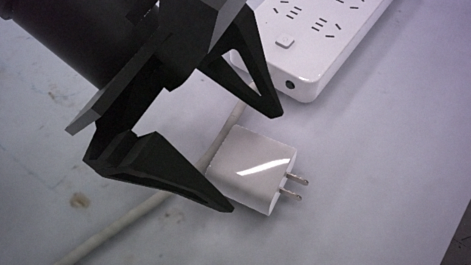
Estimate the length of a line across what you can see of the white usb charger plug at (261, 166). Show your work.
Real span ≈ 4.9 cm
Edges: (244, 204), (274, 139)
Apparent span = √((274 - 244)² + (204 - 139)²) = 72 px
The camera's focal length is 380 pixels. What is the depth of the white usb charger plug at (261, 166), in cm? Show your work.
Distance from the camera = focal length · real span / apparent span = 380 · 4.9 / 72 = 25.9 cm
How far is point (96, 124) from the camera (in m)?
0.225
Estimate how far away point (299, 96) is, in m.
0.305
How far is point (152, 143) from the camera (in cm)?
17.5
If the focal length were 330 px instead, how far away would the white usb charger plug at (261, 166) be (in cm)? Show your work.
Distance from the camera = focal length · real span / apparent span = 330 · 4.9 / 72 = 22.5 cm
